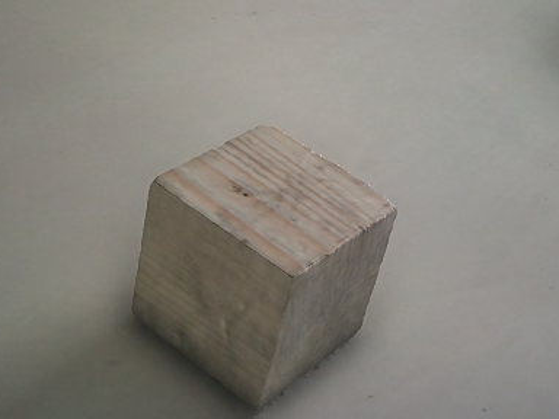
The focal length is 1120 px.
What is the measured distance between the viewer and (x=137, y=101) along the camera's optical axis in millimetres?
415

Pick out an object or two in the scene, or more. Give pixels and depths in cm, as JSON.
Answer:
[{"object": "wooden cube", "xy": [291, 249], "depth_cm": 28.4}]

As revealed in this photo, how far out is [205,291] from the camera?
0.299 metres

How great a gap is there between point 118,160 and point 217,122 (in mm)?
46

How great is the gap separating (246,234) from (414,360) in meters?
0.079

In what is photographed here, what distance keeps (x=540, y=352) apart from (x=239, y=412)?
0.102 metres

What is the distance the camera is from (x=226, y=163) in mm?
308

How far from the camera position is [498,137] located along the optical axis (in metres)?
0.444

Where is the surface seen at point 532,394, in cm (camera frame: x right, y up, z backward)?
(7.5, -5.5, -33.2)

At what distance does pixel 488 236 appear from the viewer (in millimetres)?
390

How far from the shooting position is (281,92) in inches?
17.29

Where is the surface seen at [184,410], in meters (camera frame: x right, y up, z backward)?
(-0.026, -0.054, -0.302)

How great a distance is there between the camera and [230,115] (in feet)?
1.376

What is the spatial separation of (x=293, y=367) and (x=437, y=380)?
4.8 centimetres

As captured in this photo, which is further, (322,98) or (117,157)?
(322,98)

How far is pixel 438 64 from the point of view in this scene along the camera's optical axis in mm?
482

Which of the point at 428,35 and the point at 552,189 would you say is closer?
the point at 552,189
